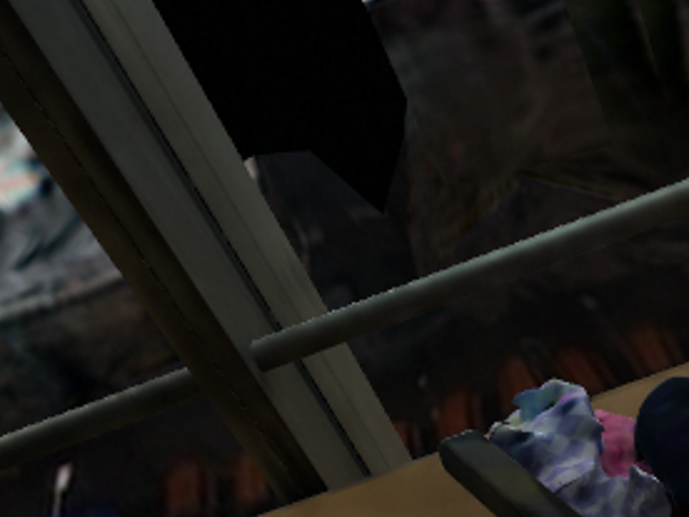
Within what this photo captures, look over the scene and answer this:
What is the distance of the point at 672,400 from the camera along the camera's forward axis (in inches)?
55.36

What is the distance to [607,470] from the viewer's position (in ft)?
4.802

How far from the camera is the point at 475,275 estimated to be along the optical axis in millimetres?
1561

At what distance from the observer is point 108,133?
1.378 metres

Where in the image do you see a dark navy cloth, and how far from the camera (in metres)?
(680, 425), 1.379 metres

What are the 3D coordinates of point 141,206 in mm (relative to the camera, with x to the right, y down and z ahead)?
(-200, -51, 1397)

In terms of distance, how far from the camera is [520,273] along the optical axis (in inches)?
61.43

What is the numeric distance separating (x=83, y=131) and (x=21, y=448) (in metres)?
0.478

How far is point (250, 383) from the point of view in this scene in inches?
62.17

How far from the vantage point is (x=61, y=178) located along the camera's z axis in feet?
4.476

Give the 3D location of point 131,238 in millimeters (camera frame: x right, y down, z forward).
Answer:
(-214, -20, 1426)

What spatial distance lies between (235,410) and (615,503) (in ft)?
1.510

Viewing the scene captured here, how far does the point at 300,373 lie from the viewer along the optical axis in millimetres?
1816
